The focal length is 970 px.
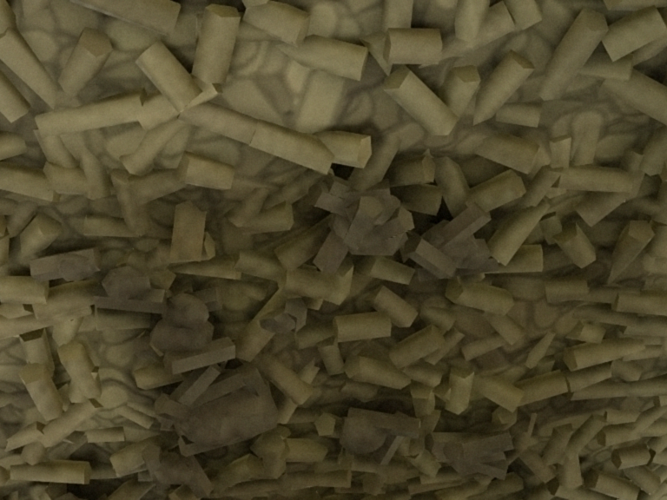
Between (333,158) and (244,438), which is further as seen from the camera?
(244,438)

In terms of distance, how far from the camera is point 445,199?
82 millimetres

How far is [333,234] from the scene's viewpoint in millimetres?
80

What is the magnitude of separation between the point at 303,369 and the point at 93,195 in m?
0.030

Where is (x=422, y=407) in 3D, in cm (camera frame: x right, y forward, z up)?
(0.9, 10.2, -1.7)

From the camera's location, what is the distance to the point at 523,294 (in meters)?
0.095

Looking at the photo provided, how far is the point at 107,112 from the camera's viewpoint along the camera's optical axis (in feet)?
0.228

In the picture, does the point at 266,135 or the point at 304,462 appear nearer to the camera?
the point at 266,135

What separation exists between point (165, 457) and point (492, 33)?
0.055 metres

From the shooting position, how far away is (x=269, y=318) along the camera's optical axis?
0.086m

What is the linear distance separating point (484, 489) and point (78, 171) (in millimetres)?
67

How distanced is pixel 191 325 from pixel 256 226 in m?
0.013

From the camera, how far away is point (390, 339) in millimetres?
96

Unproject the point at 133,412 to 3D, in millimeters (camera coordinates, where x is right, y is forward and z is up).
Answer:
(-20, 96, -16)

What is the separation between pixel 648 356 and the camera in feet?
0.339

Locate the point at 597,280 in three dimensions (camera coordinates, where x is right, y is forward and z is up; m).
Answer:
(0.026, 0.095, -0.003)

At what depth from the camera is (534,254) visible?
0.087 meters

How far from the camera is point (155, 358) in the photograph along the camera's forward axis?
9.1 cm

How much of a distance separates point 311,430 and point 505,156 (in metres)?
0.041

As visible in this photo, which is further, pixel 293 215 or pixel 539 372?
pixel 539 372
